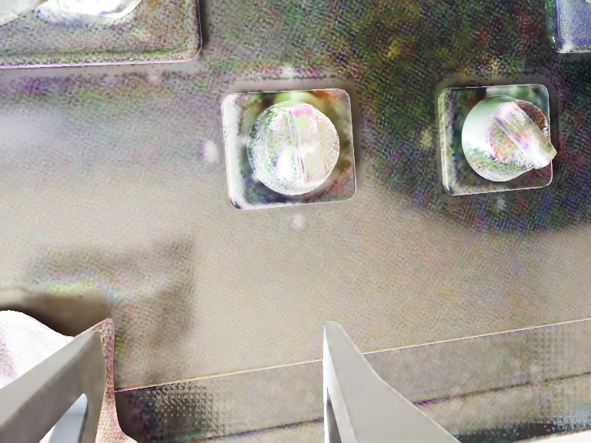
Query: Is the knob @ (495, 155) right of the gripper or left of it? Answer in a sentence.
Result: In this image, the knob @ (495, 155) sits on the gripper's right.
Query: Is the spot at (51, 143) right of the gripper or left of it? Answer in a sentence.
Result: In this image, the spot at (51, 143) sits on the gripper's left.
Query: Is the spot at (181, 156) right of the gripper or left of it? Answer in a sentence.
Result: In this image, the spot at (181, 156) sits on the gripper's left.
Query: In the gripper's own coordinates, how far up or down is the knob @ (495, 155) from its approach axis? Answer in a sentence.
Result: For the arm to point straight at the knob @ (495, 155), its up/down shift in the end effector's frame is 0.7 inches down.
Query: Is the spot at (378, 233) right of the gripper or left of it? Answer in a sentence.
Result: In this image, the spot at (378, 233) sits on the gripper's right.
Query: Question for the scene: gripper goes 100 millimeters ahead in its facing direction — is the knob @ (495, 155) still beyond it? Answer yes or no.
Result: yes
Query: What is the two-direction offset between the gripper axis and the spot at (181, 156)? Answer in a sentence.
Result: To center the spot at (181, 156) on the tool axis, the gripper moves 1.0 inches left and 0.4 inches down.
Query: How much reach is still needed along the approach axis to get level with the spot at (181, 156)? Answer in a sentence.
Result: The approach-axis offset between the TCP and the spot at (181, 156) is 4.9 inches.
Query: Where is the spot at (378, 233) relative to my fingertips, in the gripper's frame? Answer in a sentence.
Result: Using the gripper's own axes, the move from the fingertips to the spot at (378, 233) is 2.1 inches right, 1.9 inches down and 5.1 inches forward.
